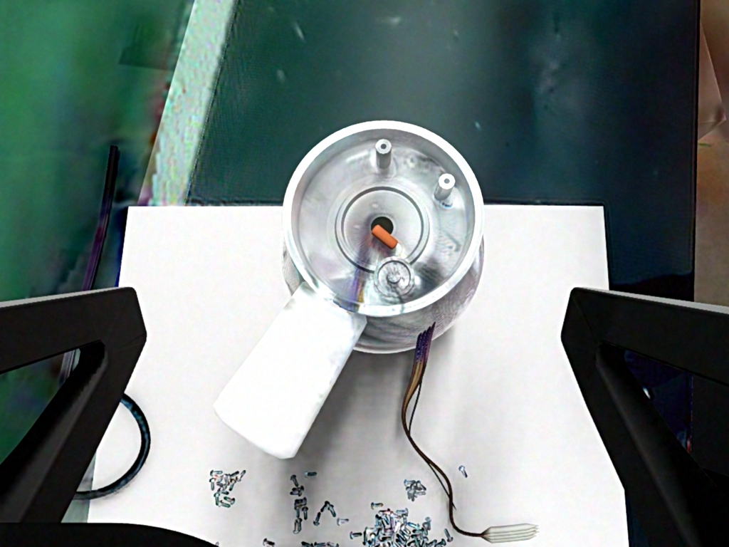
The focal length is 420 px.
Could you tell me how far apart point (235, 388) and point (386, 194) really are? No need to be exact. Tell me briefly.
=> About 0.10 m, straight-line.
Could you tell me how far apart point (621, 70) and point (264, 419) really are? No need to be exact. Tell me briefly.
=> About 0.36 m, straight-line.
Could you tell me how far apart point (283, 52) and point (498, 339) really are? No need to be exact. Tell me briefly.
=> About 0.28 m, straight-line.
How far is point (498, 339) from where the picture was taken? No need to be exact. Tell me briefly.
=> Estimated at 0.28 m.
